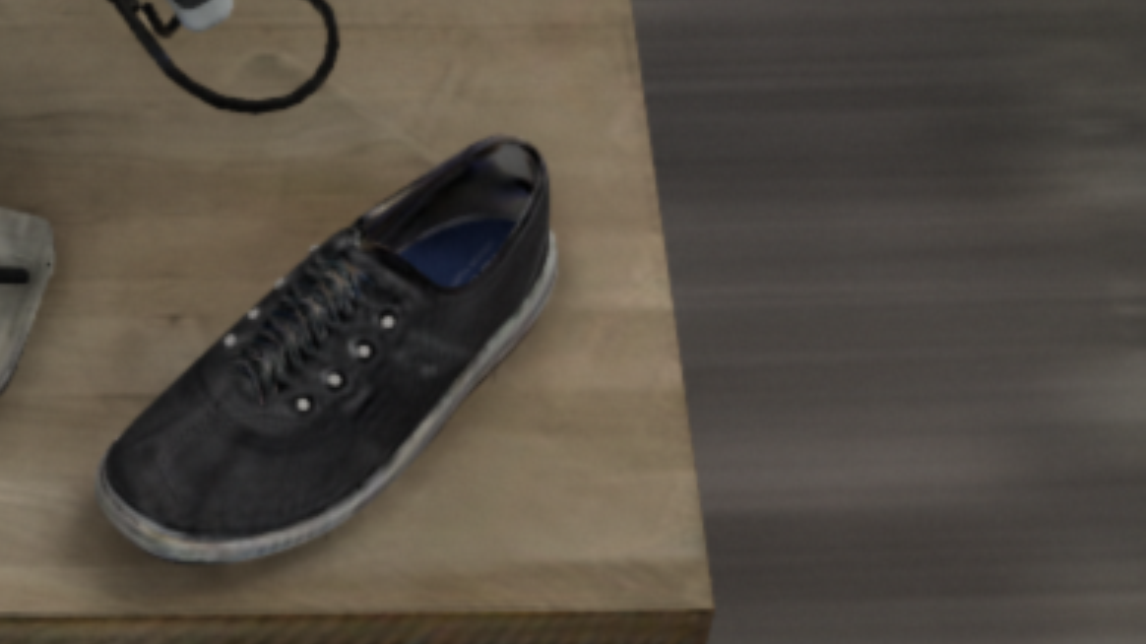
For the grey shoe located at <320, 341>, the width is 0.09 metres.
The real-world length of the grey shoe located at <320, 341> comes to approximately 0.23 metres.
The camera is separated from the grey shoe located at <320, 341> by 1.27 metres.
